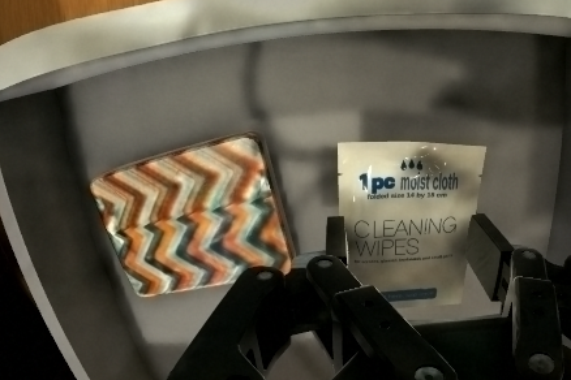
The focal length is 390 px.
For alignment with the zigzag patterned container at (x=167, y=227), the direction of travel is left.
The gripper's remaining advance to be level with the zigzag patterned container at (x=167, y=227) is 31 mm.
